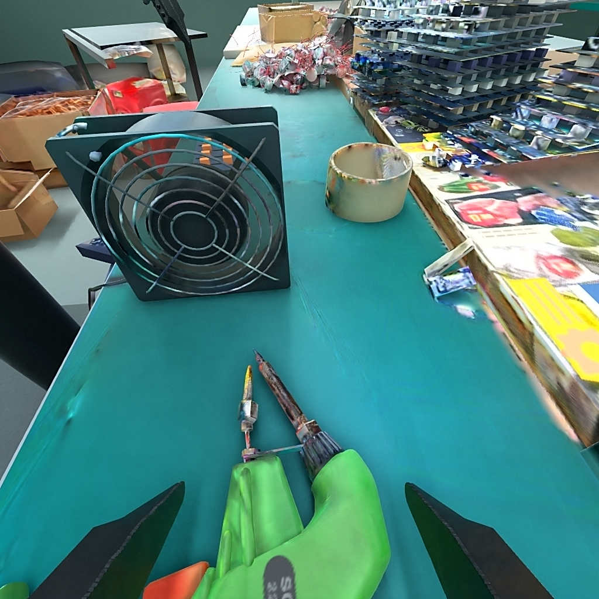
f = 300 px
Side to side, the width of the round container @ (x=374, y=174) is about 3 inches.
From the camera's viewpoint, the farther of the green soldering gun @ (x=275, y=557) and the black square fan @ (x=210, y=227) is the black square fan.
The black square fan @ (x=210, y=227) is approximately 5 inches in width.
From where the picture was taken, the round container @ (x=374, y=174) is about 13 inches away.
